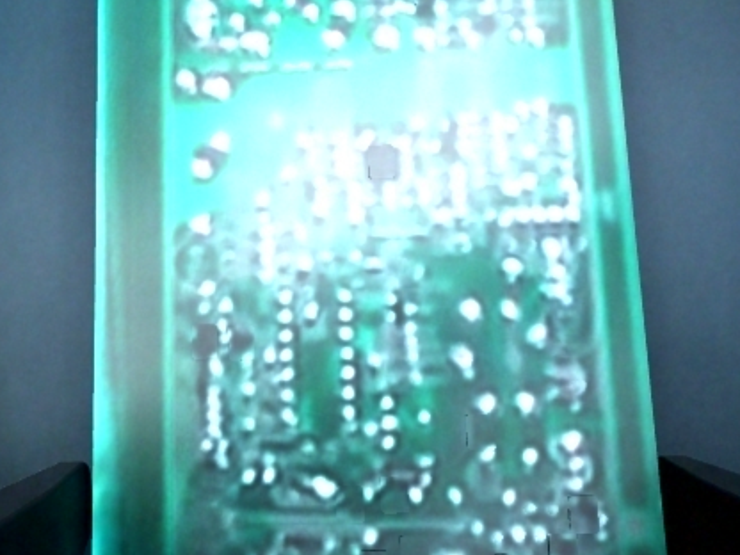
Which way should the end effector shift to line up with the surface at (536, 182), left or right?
Right
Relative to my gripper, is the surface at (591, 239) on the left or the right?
Right
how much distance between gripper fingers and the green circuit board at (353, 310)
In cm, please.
2.8 cm
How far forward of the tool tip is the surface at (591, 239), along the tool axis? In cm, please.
1.0 cm
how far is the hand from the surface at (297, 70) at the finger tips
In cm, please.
6.8 cm
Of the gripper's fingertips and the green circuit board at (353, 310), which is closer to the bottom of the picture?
The gripper's fingertips
